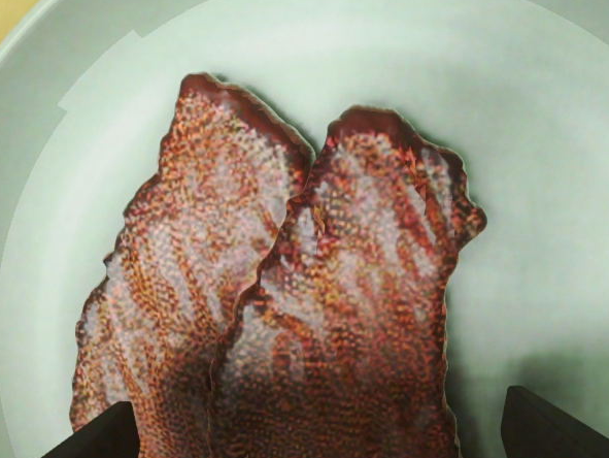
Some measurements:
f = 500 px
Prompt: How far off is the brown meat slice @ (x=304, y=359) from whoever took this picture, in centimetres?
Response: 10.8 centimetres.

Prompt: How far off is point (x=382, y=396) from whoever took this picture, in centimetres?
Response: 11.2 centimetres.

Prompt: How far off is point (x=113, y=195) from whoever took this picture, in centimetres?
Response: 13.7 centimetres.

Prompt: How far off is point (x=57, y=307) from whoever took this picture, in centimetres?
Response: 14.3 centimetres.

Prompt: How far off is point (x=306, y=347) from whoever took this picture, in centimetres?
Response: 10.8 centimetres.

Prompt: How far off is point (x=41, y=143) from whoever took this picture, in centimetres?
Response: 13.1 centimetres.

